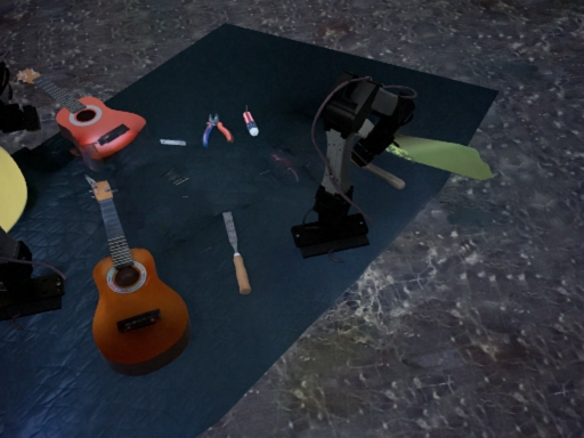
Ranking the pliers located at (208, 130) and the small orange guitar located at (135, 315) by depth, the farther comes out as the pliers.
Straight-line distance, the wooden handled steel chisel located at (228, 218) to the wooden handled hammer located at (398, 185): 49 centimeters.
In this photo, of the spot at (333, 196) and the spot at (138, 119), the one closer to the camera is the spot at (333, 196).
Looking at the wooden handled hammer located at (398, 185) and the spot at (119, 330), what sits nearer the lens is the spot at (119, 330).
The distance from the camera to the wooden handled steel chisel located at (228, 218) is 183 centimeters.
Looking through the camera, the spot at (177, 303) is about 160 centimeters away.
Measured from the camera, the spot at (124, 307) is 159 centimeters away.
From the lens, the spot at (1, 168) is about 175 centimeters away.
